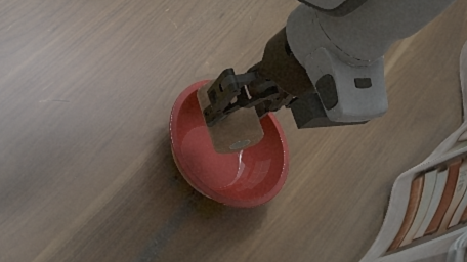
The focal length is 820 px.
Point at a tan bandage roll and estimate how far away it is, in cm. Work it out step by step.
Position in the image: (238, 124)
Endpoints: (211, 141), (259, 121)
Apparent size = √((259 - 211)² + (141 - 121)²) = 52 px
Actual size ≈ 5.8 cm
Depth = focal length × actual size / apparent size = 820 × 5.8 / 52 = 91.5 cm
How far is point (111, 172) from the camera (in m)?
0.955
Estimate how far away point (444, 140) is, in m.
1.218
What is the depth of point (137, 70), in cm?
104.0
